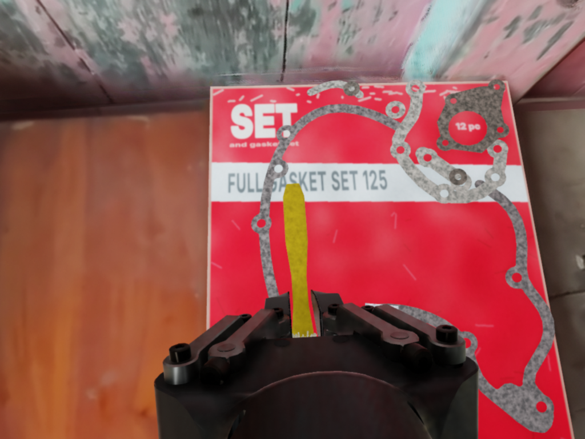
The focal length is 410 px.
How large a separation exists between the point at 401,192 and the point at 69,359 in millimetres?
252

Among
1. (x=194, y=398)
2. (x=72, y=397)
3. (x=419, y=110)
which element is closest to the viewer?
(x=194, y=398)

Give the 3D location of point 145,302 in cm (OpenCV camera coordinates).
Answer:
(-10.0, 5.6, 27.8)

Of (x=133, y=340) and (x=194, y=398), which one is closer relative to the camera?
(x=194, y=398)

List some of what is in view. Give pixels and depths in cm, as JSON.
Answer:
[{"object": "yellow handled brush", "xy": [294, 238], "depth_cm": 23.3}]

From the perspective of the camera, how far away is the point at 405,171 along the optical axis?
0.298 meters

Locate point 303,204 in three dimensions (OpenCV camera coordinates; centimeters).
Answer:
(0.6, -0.9, 24.0)

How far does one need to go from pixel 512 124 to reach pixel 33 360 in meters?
0.377

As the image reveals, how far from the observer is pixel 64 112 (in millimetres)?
312

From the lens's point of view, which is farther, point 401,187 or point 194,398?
point 401,187

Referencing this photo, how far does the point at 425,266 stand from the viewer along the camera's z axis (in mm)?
282

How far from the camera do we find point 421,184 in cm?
29.5

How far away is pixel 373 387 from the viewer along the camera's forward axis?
0.087m

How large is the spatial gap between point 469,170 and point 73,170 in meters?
0.291

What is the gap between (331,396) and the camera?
80 millimetres

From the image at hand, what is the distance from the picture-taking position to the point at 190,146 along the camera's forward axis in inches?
12.06

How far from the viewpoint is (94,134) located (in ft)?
1.009

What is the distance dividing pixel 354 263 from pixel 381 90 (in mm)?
137
